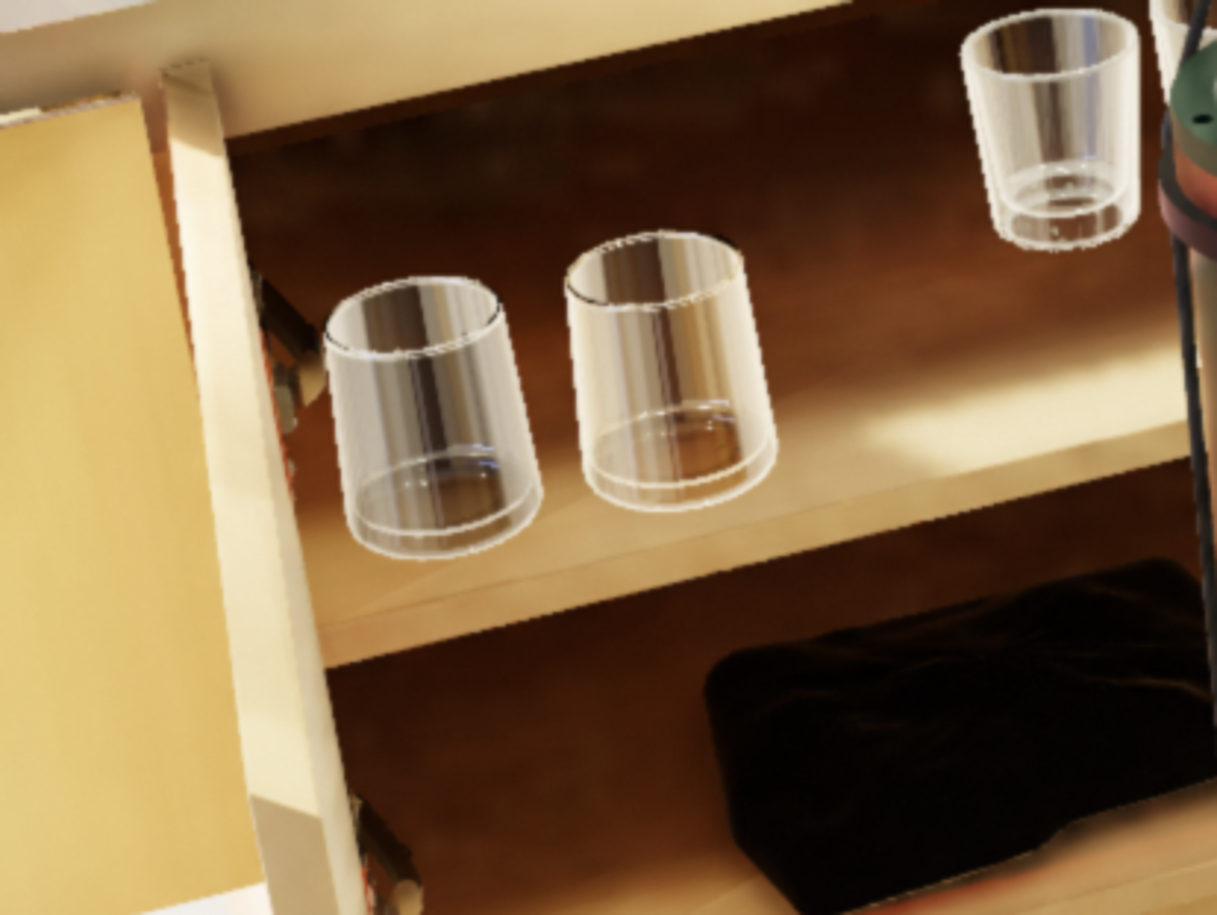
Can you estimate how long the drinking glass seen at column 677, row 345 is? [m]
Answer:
0.11 meters
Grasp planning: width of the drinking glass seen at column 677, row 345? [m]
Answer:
0.07 meters
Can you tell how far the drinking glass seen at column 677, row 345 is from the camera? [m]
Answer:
1.85 meters
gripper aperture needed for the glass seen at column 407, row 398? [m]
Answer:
0.07 meters
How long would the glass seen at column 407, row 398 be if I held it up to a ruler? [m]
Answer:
0.11 meters
